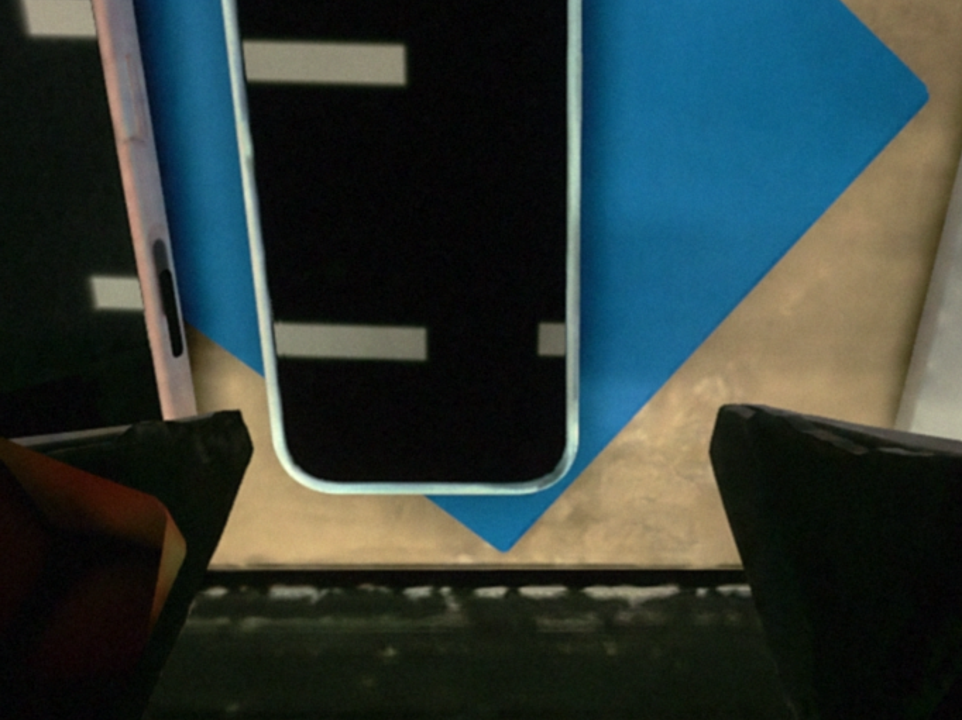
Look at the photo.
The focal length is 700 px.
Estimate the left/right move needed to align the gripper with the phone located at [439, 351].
left: 15 millimeters
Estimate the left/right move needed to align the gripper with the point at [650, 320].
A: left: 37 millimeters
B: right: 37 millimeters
B
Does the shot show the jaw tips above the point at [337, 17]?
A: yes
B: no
B
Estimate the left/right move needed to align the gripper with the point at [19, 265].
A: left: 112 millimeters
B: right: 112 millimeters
A
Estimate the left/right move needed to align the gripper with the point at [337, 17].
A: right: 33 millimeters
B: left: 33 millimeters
B
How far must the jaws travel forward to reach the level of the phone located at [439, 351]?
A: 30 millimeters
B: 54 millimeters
A
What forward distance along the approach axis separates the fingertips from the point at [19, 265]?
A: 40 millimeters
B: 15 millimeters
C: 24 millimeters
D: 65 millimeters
A
